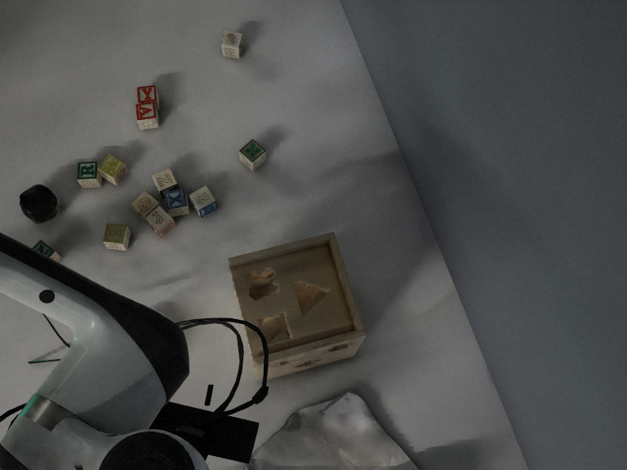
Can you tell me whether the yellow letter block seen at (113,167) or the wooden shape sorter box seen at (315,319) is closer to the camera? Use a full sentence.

Depth-wise, of the yellow letter block seen at (113,167) and the wooden shape sorter box seen at (315,319), the nearer is the wooden shape sorter box.

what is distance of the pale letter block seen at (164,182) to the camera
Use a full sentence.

The picture puts the pale letter block seen at (164,182) at a depth of 0.97 meters.

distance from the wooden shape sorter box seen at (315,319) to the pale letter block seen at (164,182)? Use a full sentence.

As the crow flies, the wooden shape sorter box seen at (315,319) to the pale letter block seen at (164,182) is 0.34 meters.

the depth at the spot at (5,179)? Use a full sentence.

The spot at (5,179) lies at roughly 1.00 meters from the camera.

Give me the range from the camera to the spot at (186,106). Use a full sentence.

The scene depth at the spot at (186,106) is 1.06 meters.

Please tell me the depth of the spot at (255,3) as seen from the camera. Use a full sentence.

The spot at (255,3) is at a depth of 1.14 meters.

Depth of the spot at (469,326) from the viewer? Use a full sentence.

Seen from the camera, the spot at (469,326) lies at a depth of 0.95 meters.

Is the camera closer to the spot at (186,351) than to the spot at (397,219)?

Yes.

